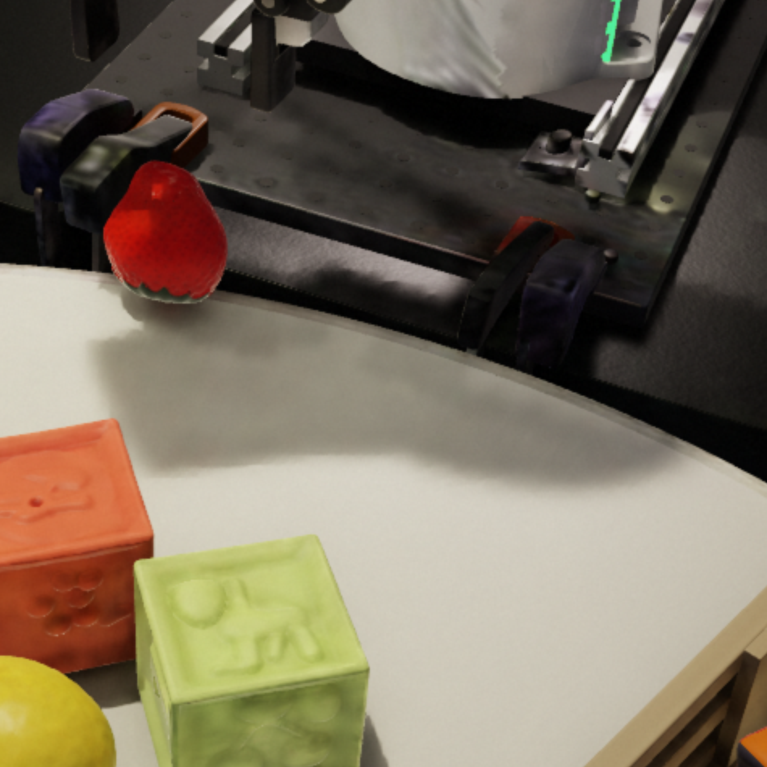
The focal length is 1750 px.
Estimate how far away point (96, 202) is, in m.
0.762
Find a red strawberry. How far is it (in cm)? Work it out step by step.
Position in the image: (168, 209)
Edge pixels: (116, 205), (224, 269)
Apparent size = √((224 − 116)² + (269 − 205)²) = 126 px
Physical size ≈ 4.5 cm
Distance from the camera = focal length × physical size ÷ apparent size = 1750 × 4.5 ÷ 126 = 62.5 cm
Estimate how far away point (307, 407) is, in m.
0.622
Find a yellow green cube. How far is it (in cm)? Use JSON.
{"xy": [244, 701], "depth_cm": 46.2}
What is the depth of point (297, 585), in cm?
49.0
